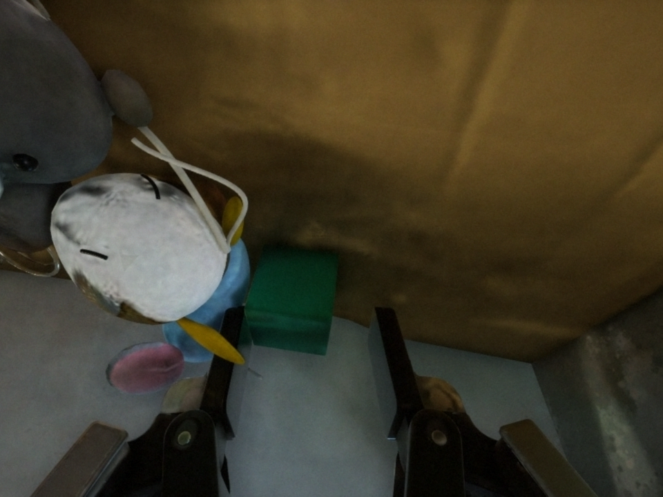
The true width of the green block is 29 mm.
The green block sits 111 mm from the camera.
